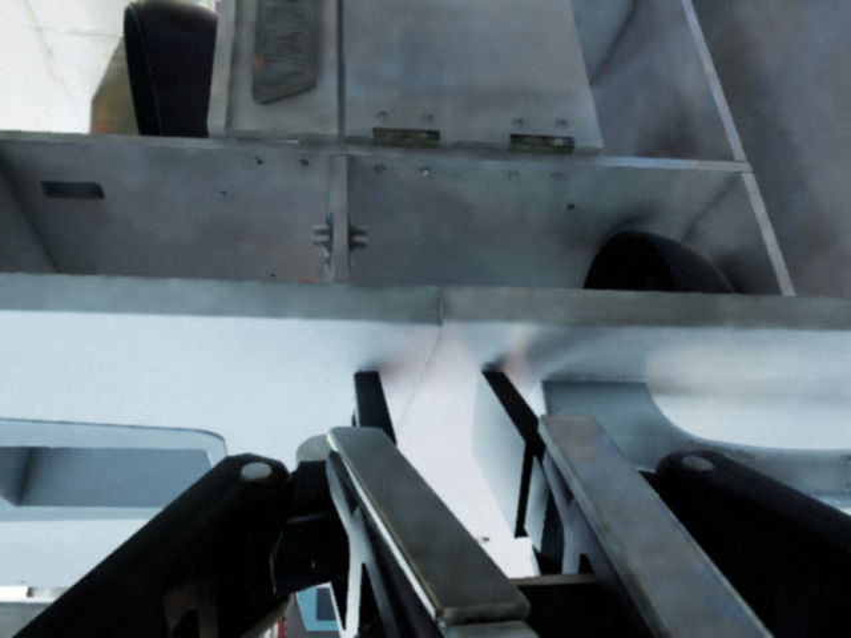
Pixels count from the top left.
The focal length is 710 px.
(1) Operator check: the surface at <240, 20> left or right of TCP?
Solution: left
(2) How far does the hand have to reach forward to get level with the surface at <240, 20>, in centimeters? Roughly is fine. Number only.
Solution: 42
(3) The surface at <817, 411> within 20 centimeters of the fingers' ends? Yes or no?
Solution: Yes
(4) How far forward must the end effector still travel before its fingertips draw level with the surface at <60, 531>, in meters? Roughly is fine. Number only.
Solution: 0.13
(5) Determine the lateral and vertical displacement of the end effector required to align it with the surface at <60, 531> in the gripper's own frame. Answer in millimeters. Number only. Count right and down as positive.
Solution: -144, 124
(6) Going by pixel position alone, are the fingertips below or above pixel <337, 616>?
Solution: Above
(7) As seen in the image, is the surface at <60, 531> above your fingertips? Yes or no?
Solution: No
